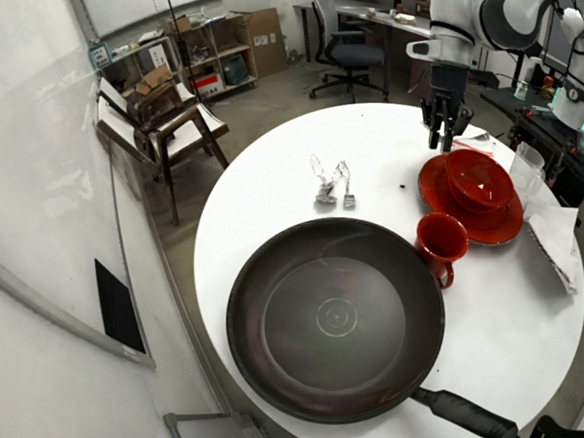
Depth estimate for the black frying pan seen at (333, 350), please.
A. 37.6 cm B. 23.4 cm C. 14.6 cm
A.
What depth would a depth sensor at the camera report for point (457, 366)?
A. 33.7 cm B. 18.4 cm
A.
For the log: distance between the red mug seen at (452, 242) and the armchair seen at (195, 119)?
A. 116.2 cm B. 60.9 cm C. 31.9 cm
A.
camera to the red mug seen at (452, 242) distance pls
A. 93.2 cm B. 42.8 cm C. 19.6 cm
B.
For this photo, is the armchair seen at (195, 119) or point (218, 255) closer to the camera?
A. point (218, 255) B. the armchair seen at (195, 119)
A.
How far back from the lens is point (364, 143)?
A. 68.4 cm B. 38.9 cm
A.
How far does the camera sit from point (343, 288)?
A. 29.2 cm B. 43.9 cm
B.
